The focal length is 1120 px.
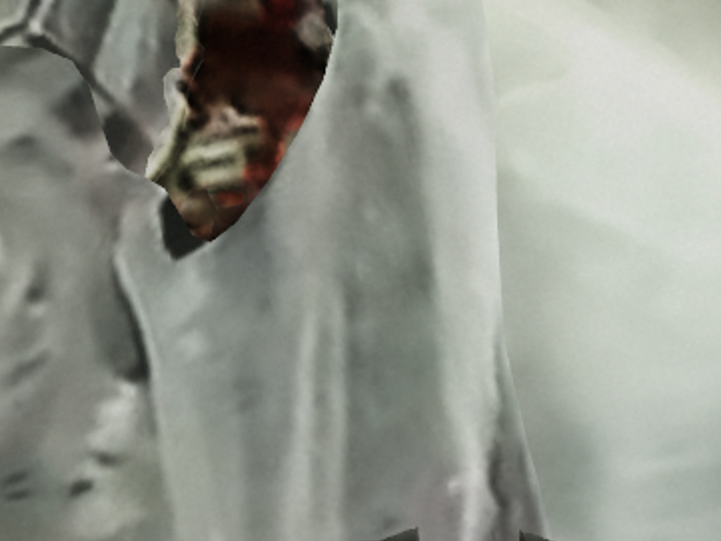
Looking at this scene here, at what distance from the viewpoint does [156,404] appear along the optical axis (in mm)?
293

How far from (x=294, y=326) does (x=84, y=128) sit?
0.10 m

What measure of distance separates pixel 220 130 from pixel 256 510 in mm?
143

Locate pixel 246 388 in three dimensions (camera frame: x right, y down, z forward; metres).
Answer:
(-0.028, 0.029, 0.272)

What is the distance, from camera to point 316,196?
0.852 feet

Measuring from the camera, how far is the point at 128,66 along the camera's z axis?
1.251 ft

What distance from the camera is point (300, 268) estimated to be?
0.851 feet

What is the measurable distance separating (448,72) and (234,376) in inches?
3.76

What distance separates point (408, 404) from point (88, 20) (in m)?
0.17

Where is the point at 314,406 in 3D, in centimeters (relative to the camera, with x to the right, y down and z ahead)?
(-1.2, 3.4, 28.1)

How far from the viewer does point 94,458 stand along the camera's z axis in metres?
0.32

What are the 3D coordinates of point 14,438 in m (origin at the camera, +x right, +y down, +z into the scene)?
(-0.103, 0.050, 0.332)

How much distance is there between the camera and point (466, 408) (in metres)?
0.34

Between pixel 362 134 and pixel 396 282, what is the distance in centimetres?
4.1

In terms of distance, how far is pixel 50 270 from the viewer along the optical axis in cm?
31.3

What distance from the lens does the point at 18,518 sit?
0.33m

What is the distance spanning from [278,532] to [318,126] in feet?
0.34

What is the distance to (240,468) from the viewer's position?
0.909 feet
